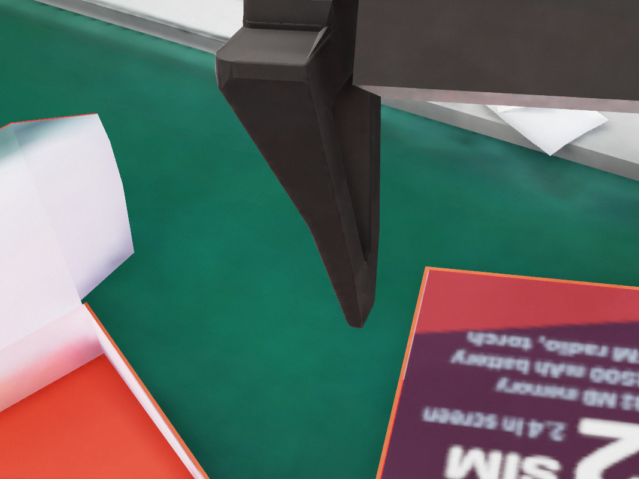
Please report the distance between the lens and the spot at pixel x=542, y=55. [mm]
It's 195 millimetres away.
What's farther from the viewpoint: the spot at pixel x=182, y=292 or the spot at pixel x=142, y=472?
The spot at pixel x=182, y=292 is farther.
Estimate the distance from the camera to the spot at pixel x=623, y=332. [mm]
Around 389 millimetres.
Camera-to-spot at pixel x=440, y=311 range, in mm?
Roughly 402 millimetres.
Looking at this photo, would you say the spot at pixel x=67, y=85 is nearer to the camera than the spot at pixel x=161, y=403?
no
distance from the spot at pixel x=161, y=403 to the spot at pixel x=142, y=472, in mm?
59 millimetres or so.
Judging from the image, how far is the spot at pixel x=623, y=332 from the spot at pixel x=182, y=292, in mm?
Best guess: 164 millimetres.
